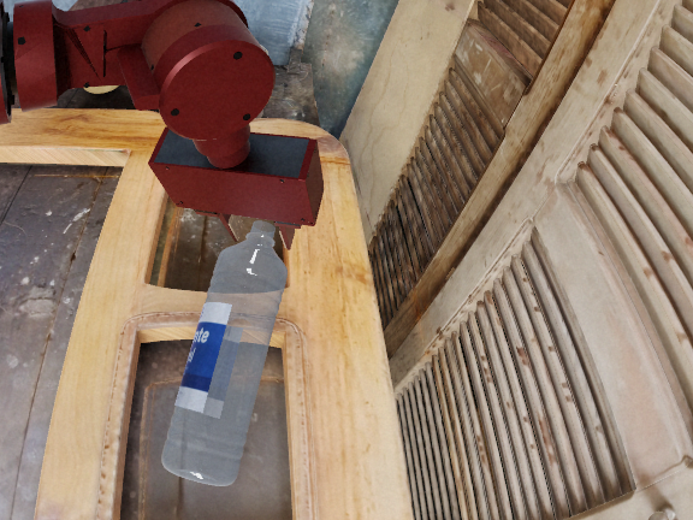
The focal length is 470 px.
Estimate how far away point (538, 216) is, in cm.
55.2
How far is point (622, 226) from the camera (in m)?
0.420
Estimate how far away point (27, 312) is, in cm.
51.4
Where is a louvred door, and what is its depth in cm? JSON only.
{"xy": [688, 128], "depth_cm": 34.2}
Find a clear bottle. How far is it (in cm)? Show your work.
Location: (248, 283)
Edge pixels: (192, 342), (265, 360)
Apparent size = √((265 - 192)² + (360 - 342)²) = 75 px
Physical size ≈ 7.2 cm
Distance = focal length · physical size / apparent size = 470 · 7.2 / 75 = 45.1 cm
